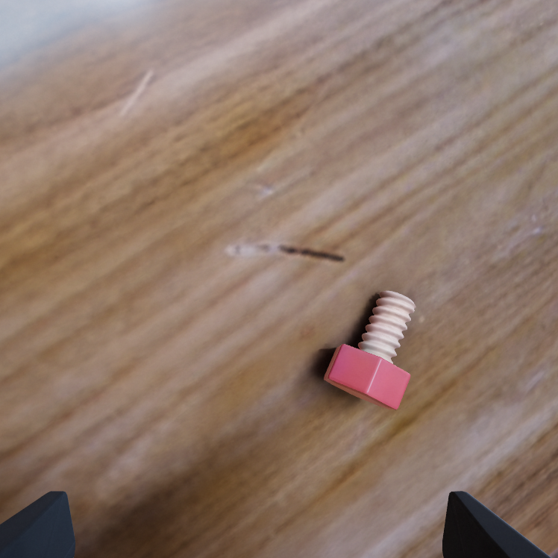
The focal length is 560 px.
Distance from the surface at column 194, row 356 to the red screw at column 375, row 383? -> 5.3 cm
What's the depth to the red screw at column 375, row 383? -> 16.1 cm
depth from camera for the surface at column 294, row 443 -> 18.5 cm
